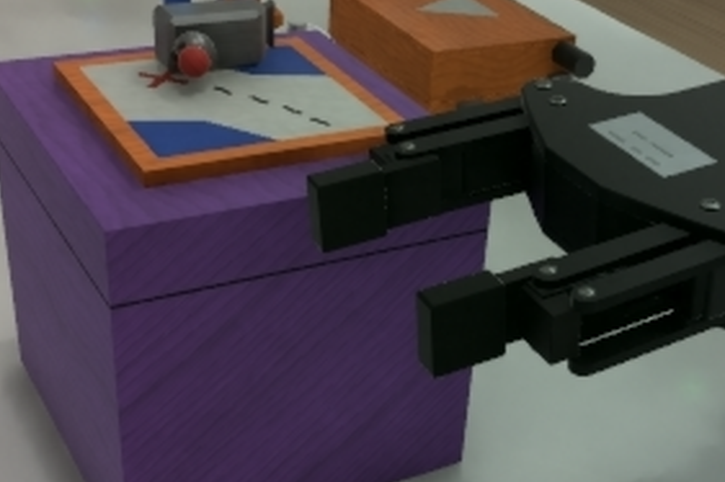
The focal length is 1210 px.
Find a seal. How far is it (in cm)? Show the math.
Location: (251, 24)
Edge pixels: (154, 42), (273, 32)
Size in the image = √((273 - 154)² + (42 - 32)²) = 119 px
True size ≈ 3.8 cm
Depth = focal length · true size / size in the image = 1210 · 3.8 / 119 = 38.6 cm
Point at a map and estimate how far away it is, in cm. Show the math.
Location: (292, 101)
Edge pixels: (93, 125), (373, 96)
Size in the image = √((373 - 93)² + (125 - 96)²) = 281 px
True size ≈ 8.2 cm
Depth = focal length · true size / size in the image = 1210 · 8.2 / 281 = 35.3 cm
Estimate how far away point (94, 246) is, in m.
0.299
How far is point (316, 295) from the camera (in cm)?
33.3
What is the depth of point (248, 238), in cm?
31.1
